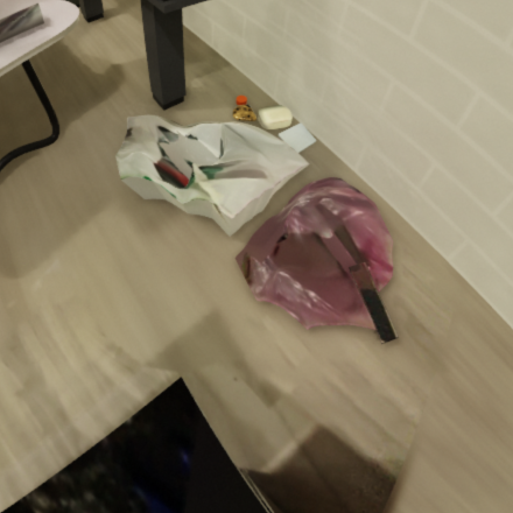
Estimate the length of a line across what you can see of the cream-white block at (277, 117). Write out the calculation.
Physical span ≈ 6.7 cm
Edge pixels: (257, 117), (292, 117)
Span in the image = 292 - 257 = 35 px
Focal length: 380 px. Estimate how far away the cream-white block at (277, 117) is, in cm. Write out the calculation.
Distance from the camera = focal length × physical span / span in the image = 380 × 6.7 / 35 = 72.7 cm
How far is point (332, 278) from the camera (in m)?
0.54
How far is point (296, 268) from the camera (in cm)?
53.6
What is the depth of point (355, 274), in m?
0.55
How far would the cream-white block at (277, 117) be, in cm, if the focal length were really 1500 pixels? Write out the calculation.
Distance from the camera = focal length × physical span / span in the image = 1500 × 6.7 / 35 = 287.1 cm
